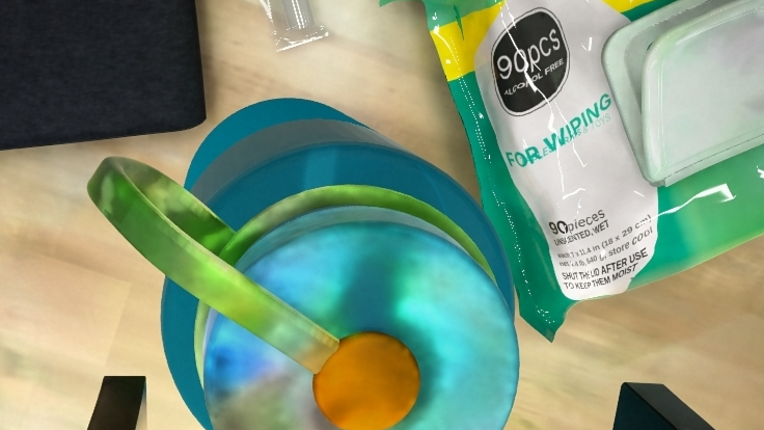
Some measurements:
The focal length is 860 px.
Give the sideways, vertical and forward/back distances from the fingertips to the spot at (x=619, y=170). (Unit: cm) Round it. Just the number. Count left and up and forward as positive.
(-12, 2, 17)
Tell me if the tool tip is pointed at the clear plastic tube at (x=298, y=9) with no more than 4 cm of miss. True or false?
False.
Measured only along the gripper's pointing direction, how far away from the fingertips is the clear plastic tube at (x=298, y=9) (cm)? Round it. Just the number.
21
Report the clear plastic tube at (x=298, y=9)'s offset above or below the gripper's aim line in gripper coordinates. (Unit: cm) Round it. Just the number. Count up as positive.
8
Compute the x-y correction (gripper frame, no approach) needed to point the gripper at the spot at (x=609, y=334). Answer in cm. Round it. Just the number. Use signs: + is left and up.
(-15, -7)
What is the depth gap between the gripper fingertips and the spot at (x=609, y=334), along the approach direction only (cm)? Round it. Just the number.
22
